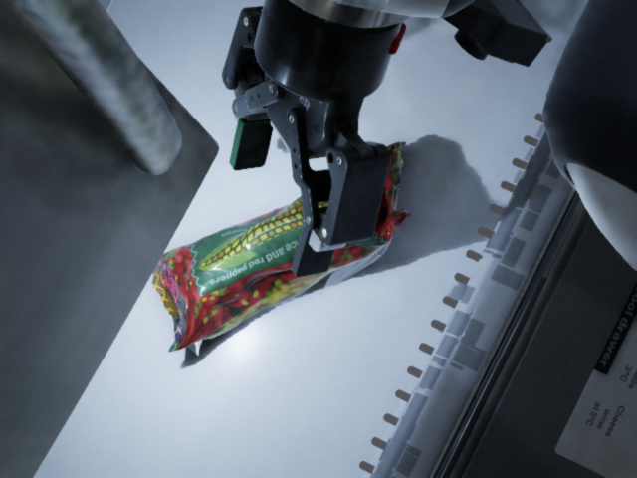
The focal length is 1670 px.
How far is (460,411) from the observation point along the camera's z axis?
87.2cm

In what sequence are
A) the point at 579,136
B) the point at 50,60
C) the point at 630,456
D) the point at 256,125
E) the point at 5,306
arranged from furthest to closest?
the point at 256,125, the point at 630,456, the point at 5,306, the point at 50,60, the point at 579,136

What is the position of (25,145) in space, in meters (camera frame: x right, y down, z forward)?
(-0.122, -0.039, 0.696)

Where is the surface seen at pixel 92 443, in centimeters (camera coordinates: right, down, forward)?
(-14.1, 12.7, 104.1)

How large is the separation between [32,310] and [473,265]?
1.105ft

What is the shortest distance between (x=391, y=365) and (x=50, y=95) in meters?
0.38

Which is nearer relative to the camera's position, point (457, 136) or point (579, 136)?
point (579, 136)

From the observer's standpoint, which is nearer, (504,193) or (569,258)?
(569,258)

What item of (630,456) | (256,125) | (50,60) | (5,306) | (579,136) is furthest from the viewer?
(256,125)

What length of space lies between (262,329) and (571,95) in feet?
2.24

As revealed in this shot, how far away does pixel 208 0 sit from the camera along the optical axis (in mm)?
1099

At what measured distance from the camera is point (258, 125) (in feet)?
3.26

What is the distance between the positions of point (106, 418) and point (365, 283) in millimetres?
182

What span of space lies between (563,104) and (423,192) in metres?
0.67

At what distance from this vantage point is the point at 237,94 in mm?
995

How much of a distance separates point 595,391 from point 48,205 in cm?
28.5

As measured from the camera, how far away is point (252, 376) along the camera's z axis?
102.9cm

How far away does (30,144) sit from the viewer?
2.296 ft

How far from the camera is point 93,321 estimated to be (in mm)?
834

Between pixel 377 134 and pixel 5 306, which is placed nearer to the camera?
pixel 5 306

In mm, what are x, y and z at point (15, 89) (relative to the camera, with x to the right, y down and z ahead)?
(-121, -60, 669)

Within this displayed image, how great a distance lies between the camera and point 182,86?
3.568 feet

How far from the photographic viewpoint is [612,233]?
374mm
